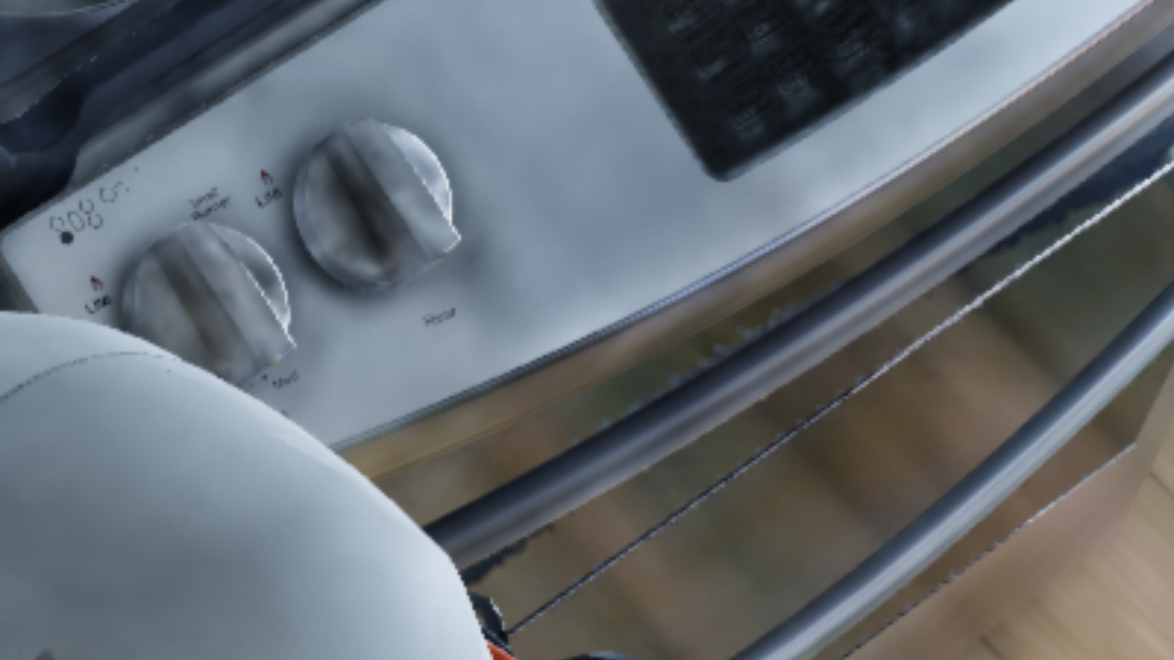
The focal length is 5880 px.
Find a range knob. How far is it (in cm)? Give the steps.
Position in the image: (380, 209)
Edges: (335, 129), (410, 279)
Size in pixels = sqrt((410 - 335)^2 + (279 - 129)^2) = 168 px
Actual size: about 5.4 cm
Depth = focal length * actual size / size in pixels = 5880 * 5.4 / 168 = 189.0 cm
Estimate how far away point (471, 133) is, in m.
1.922
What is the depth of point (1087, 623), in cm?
292.1
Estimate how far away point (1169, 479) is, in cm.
297.1
